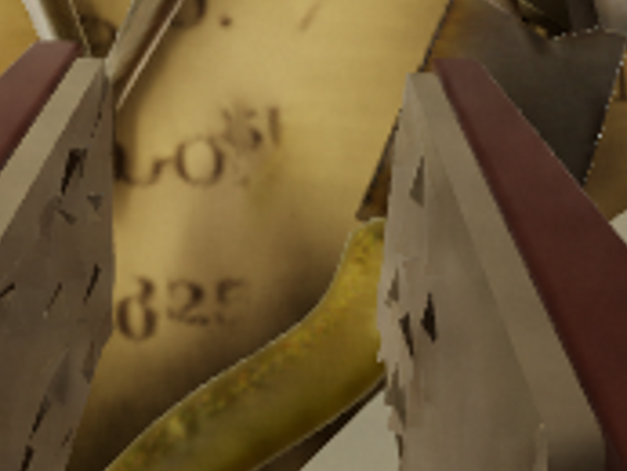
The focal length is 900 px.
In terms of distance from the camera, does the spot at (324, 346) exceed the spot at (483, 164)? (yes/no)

Yes

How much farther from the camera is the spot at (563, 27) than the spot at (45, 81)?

4.6 cm

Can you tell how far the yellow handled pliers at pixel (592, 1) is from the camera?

9.7 cm

